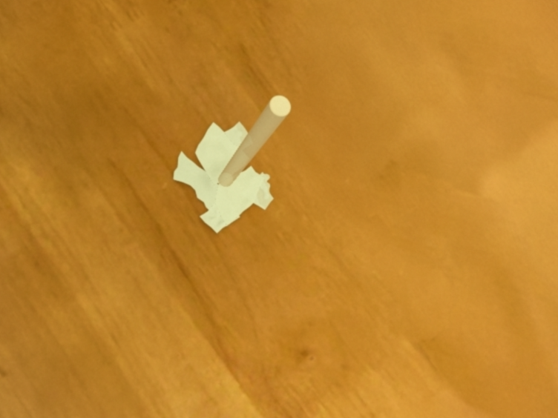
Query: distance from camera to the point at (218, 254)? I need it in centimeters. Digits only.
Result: 25.0
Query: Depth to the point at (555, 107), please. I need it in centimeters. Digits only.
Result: 27.4
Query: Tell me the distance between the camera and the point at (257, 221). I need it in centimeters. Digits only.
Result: 25.4
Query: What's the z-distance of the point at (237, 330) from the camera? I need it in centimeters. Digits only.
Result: 24.5
